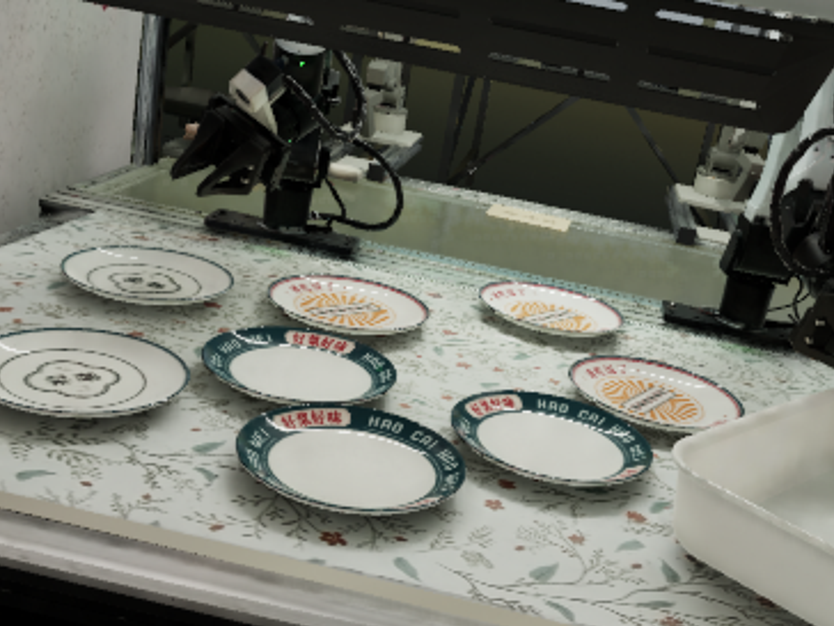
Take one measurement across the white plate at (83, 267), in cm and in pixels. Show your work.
Real size ≈ 17.9 cm
Edges: (60, 266), (233, 285)
Size in pixels = √((233 − 60)² + (285 − 266)²) = 174 px
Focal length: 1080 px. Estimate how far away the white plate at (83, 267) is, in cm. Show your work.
Distance from the camera = focal length × real size / size in pixels = 1080 × 17.9 / 174 = 111.1 cm
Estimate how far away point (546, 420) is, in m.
1.002
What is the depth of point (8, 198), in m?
1.346
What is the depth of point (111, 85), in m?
1.579
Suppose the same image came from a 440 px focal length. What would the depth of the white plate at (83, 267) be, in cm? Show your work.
Distance from the camera = focal length × real size / size in pixels = 440 × 17.9 / 174 = 45.3 cm
